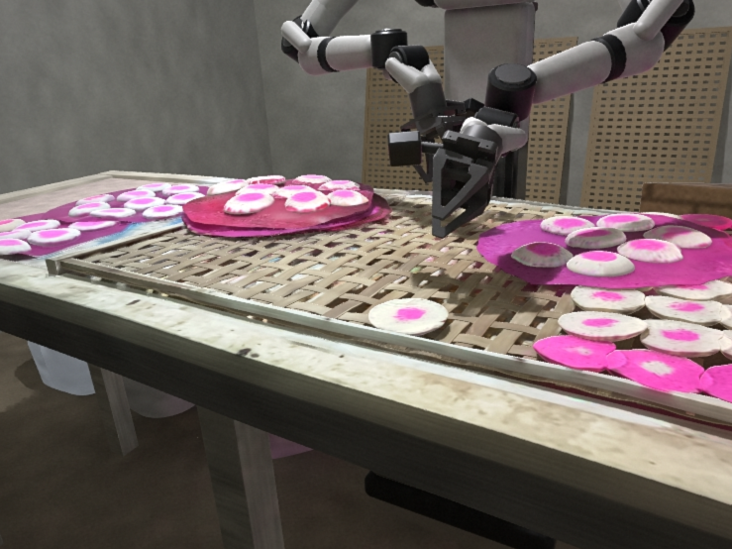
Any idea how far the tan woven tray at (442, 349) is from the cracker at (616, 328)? Around 17.3 cm, point to point.
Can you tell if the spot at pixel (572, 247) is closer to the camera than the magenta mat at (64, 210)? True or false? true
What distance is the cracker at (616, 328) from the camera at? That's 54.9 cm.
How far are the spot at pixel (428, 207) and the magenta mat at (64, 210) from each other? Estimated: 79.9 cm.
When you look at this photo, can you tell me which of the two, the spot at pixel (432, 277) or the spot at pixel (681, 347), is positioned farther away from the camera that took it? The spot at pixel (432, 277) sits farther back.
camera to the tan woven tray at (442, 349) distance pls Somewhere near 54.0 cm.
